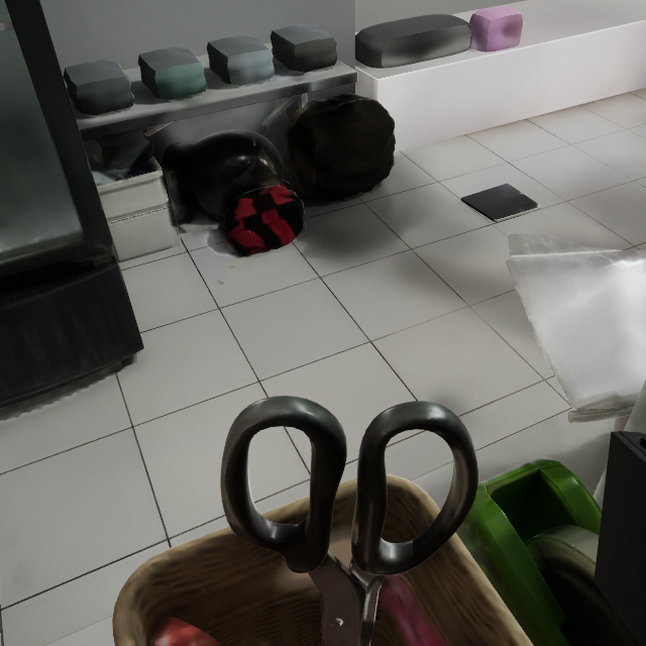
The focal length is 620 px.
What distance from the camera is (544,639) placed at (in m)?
0.268

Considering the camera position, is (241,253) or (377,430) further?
(241,253)

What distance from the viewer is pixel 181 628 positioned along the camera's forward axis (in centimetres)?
22.1

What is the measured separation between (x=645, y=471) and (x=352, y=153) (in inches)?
77.45

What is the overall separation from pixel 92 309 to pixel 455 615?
1256mm

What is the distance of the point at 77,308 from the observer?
1.326 meters

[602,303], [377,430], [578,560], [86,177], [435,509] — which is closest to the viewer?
[377,430]

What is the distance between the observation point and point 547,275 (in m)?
0.354

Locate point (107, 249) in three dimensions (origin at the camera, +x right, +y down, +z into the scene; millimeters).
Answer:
(-472, -160, 1356)

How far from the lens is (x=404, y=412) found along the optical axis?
0.189 metres

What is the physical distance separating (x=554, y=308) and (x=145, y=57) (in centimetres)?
160.4

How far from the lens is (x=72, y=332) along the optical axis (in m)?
1.348

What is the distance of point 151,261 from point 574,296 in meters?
1.646

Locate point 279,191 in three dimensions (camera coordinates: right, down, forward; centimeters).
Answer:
(-13.2, -39.5, 185.6)

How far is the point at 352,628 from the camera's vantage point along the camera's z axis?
0.250 m

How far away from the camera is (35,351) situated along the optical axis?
1325 millimetres
